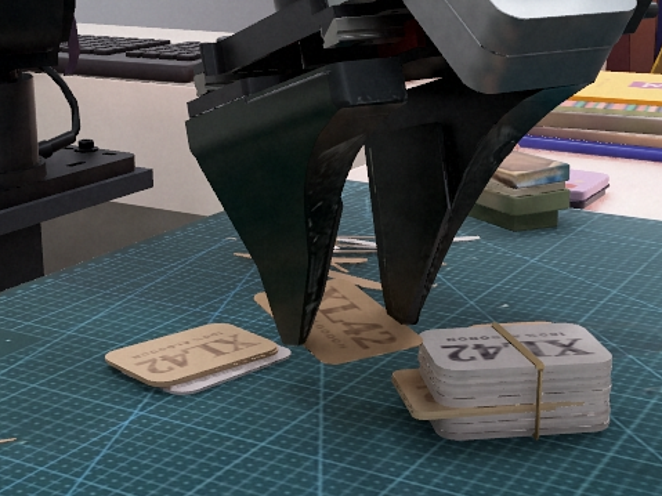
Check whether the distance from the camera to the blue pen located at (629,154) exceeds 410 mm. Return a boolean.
true
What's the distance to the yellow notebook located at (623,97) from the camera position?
893 mm
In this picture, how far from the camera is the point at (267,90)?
343 mm
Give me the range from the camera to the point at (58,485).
363 mm
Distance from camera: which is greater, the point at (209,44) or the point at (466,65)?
the point at (209,44)
